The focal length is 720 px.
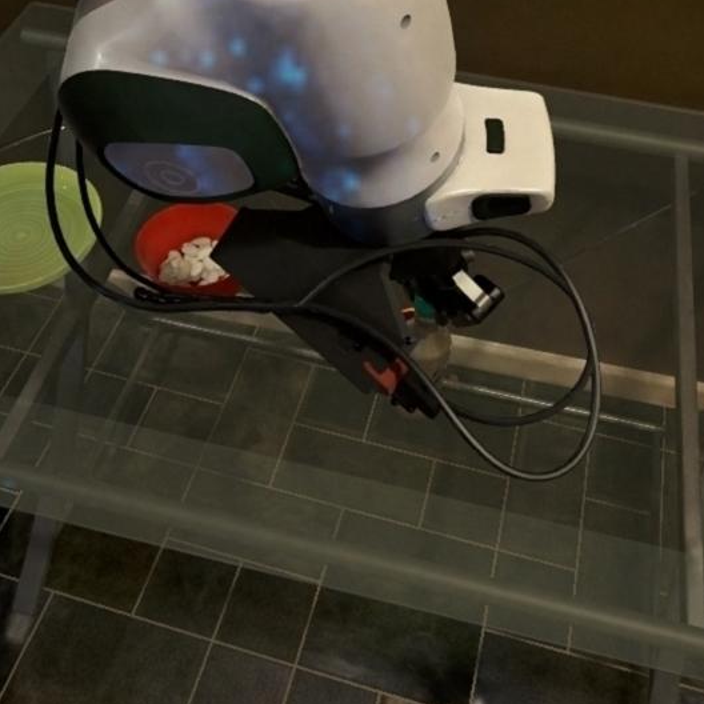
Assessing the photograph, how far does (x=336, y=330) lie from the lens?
1.285 feet

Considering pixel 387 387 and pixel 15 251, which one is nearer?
pixel 387 387

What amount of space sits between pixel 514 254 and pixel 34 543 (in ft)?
3.96

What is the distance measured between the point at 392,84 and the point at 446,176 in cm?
8.5

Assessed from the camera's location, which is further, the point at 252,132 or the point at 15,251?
the point at 15,251

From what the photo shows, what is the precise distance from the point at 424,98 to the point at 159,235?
0.53 meters

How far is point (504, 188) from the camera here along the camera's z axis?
0.36 meters

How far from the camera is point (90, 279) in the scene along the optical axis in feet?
1.58

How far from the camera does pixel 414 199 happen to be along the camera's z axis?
0.36m

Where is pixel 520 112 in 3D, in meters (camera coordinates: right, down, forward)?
(0.089, -0.126, 0.379)

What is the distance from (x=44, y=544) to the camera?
1311 millimetres

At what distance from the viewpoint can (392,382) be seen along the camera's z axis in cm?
38.0

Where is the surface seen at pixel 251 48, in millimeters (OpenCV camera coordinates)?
(-37, -113, 270)

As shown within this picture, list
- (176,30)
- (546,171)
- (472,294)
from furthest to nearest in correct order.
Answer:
(472,294) → (546,171) → (176,30)

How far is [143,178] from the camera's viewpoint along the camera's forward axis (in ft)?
1.11

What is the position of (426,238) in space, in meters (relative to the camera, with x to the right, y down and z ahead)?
(0.042, -0.064, 0.407)

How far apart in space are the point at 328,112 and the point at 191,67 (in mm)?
57

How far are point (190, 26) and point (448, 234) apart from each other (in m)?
0.19

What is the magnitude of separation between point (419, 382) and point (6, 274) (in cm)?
57.6

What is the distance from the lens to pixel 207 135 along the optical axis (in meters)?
0.30

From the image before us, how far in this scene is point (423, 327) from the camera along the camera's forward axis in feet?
1.91

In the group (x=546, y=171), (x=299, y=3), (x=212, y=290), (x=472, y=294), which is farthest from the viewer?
(x=212, y=290)

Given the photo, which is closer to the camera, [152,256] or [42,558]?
[152,256]
